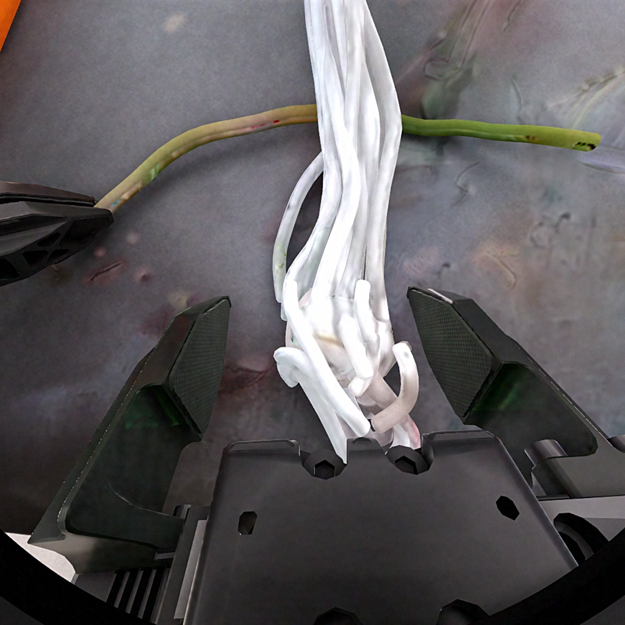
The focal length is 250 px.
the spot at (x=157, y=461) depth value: 2.4 in
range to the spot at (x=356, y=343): 3.2 in
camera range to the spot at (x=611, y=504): 1.3 in
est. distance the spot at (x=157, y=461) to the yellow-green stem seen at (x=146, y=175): 5.0 in
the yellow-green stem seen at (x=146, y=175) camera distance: 4.8 in
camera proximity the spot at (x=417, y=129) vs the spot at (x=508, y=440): the spot at (x=508, y=440)
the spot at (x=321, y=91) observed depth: 4.3 in
